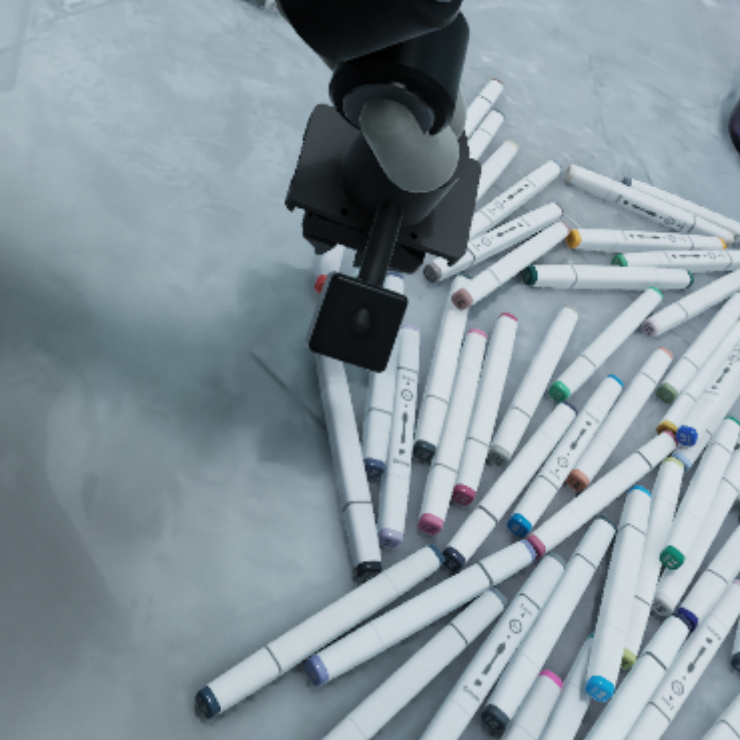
From the camera's viewpoint, the farther of point (27,522) and point (155,305) is point (155,305).
Along the camera's viewing axis, point (45,720) is 46.4 cm out.
The estimated depth of point (119,79) from the camera is 70.9 cm.
From the viewpoint of this photo, point (660,85) is 98.2 cm away.
